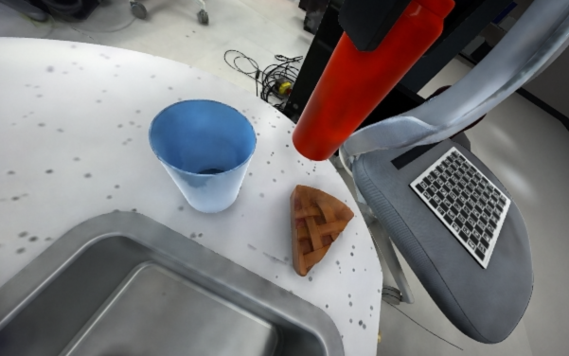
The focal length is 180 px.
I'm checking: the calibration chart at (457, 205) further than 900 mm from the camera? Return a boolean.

false

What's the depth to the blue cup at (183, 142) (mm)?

113 mm

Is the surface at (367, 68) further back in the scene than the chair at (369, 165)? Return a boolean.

false

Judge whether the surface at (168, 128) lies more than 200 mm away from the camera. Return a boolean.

false

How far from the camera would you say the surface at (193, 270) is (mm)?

116 mm

